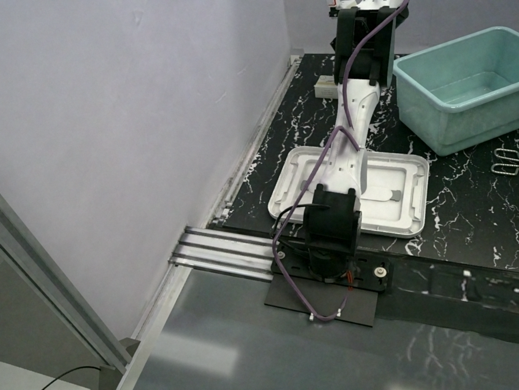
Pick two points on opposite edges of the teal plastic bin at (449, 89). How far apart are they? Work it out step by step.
Real span ≈ 23.6 cm
Edge pixels: (447, 41), (481, 142)
Apparent span = sqrt((481 - 447)^2 + (142 - 41)^2) = 107 px
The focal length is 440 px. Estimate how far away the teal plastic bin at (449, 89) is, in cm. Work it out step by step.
Distance = focal length * real span / apparent span = 440 * 23.6 / 107 = 97.0 cm
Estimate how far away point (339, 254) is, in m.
0.712
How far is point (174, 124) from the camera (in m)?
0.826
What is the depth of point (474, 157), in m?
0.915
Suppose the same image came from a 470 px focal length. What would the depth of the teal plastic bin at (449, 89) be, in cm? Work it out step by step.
Distance = focal length * real span / apparent span = 470 * 23.6 / 107 = 103.7 cm
